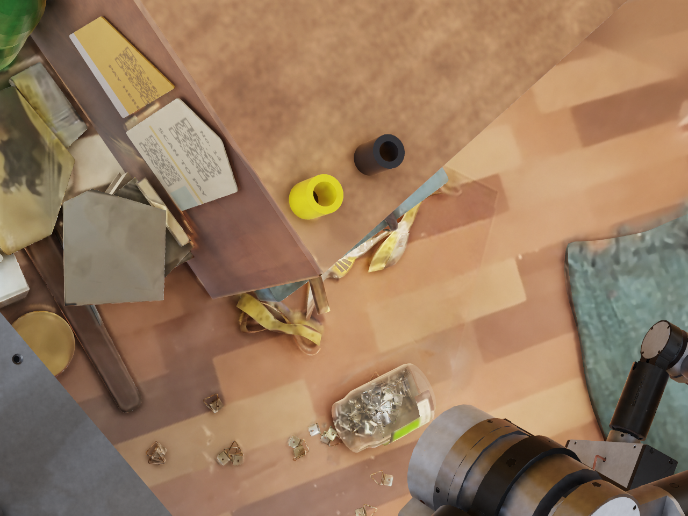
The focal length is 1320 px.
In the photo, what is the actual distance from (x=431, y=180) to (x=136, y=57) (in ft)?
1.508

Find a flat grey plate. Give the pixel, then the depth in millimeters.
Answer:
(94, 263), 1453 millimeters

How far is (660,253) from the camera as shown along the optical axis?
1.881 m

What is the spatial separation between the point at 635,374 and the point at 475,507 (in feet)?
1.979

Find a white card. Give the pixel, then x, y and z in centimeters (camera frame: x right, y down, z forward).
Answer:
(191, 156), at (-15.9, -10.5, 137.6)

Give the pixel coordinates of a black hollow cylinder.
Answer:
[383, 157]

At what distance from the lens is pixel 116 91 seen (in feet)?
4.742

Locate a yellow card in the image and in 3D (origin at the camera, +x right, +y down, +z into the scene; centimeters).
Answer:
(114, 59), at (-24.1, -20.9, 139.0)

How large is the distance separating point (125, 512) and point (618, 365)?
0.852 m

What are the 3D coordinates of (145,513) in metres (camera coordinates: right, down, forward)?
(-0.182, 0.233, 1.210)

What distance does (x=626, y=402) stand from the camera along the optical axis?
4.753ft

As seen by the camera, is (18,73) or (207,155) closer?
(207,155)

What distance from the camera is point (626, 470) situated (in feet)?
4.531

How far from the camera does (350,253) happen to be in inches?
66.77

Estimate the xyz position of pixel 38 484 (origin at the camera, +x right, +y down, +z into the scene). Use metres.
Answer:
(-0.271, 0.201, 1.175)

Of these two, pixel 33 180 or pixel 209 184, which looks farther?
pixel 33 180

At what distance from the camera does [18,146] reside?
5.032ft

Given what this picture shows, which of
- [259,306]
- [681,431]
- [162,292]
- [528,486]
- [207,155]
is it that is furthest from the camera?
[681,431]

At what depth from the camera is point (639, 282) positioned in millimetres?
1843

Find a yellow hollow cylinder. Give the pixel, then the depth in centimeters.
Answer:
(332,190), 126.2 centimeters

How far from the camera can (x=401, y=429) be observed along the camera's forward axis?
1644 millimetres

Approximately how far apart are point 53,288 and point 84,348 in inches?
3.12
